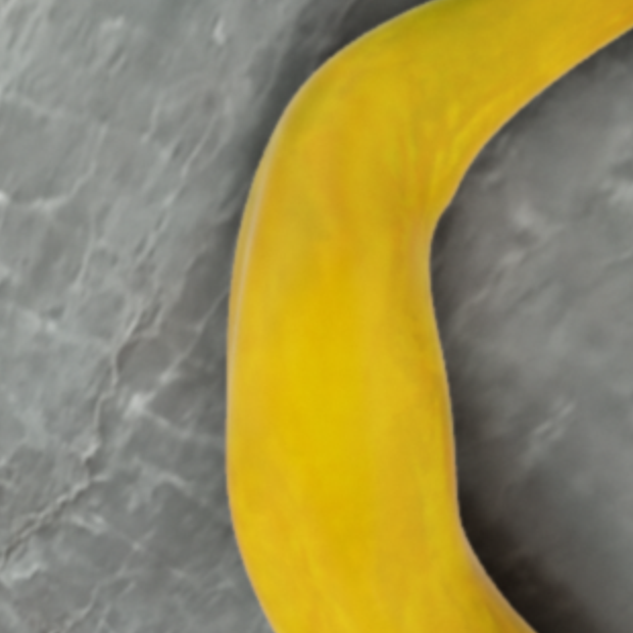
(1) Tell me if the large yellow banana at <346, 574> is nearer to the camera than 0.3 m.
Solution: Yes
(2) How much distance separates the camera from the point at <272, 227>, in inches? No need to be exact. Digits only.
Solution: 5
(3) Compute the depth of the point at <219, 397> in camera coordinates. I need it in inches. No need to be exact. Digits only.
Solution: 7
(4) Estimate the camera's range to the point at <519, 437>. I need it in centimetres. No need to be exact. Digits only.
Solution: 17
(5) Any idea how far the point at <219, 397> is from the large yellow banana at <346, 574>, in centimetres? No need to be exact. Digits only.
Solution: 5
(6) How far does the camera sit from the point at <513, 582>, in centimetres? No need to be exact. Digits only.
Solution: 17
